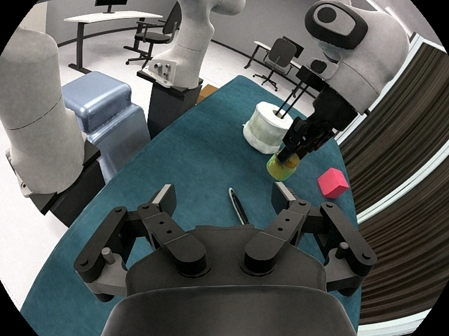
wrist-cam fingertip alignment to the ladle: Right by 4.0 centimetres, down by 12.3 centimetres
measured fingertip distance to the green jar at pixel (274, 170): 21.7 centimetres
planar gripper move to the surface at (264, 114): Right by 11.3 centimetres, up by 7.1 centimetres
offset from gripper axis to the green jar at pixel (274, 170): Right by 10.6 centimetres, down by 4.2 centimetres
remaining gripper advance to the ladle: 12.5 centimetres
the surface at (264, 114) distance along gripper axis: 32.3 centimetres
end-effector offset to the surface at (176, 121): Left by 12.1 centimetres, up by 5.4 centimetres, forward by 31.6 centimetres
